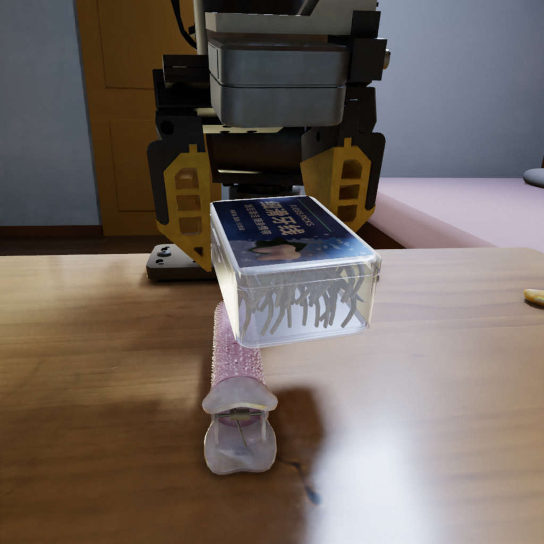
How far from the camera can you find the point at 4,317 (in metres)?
0.284

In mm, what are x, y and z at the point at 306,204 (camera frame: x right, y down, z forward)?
(18, -35, 224)

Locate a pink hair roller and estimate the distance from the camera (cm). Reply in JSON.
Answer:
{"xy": [244, 386], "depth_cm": 16.9}

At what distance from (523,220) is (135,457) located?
6.629 feet

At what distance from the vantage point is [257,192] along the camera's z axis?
0.345m

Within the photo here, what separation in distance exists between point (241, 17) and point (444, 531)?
0.177 metres

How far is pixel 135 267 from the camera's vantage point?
1.259 feet

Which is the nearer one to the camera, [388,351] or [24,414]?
[24,414]

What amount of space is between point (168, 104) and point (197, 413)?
14.7cm

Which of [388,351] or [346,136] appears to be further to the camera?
[388,351]

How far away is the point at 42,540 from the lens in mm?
137

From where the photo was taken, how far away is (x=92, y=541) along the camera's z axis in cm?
13.7

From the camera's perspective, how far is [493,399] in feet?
0.692

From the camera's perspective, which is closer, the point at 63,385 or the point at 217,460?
the point at 217,460

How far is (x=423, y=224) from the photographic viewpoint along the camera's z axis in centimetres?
200.7

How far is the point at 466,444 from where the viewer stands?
0.181m

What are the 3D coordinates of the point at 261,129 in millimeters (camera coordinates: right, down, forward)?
(-6, -83, 250)

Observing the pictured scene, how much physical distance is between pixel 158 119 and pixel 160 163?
18 mm
